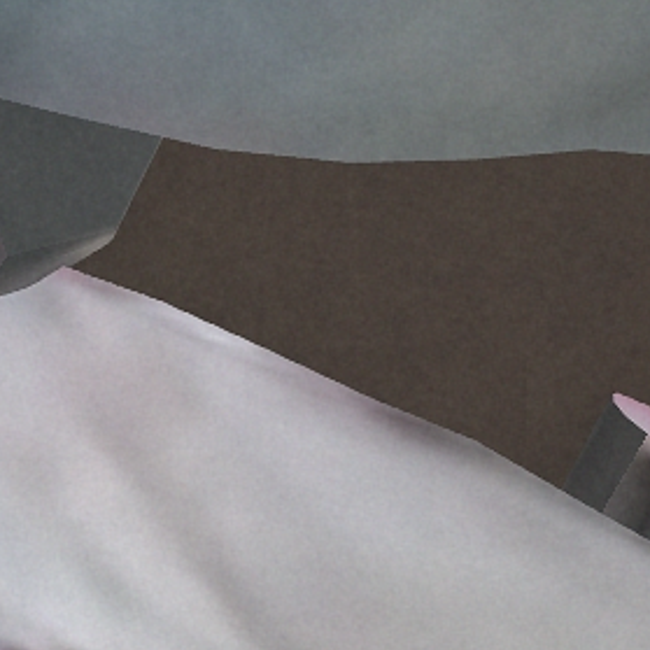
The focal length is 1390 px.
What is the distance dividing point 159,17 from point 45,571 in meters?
0.046

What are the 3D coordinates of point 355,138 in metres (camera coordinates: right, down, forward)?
(0.001, -0.006, 0.047)

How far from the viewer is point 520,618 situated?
0.068 metres

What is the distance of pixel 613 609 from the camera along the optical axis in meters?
0.064

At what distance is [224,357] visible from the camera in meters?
0.067

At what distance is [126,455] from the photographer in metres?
0.074

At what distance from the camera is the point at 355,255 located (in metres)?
0.129

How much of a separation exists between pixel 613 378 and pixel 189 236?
42 mm

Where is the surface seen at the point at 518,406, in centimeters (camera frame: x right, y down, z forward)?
(1.8, 0.8, 12.9)

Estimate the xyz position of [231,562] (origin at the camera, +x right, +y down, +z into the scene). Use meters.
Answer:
(-0.005, 0.013, 0.076)

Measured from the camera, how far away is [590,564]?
2.46 inches

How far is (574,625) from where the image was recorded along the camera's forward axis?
2.61 inches

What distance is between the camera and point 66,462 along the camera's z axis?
76 mm

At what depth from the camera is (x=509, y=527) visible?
6.4 centimetres
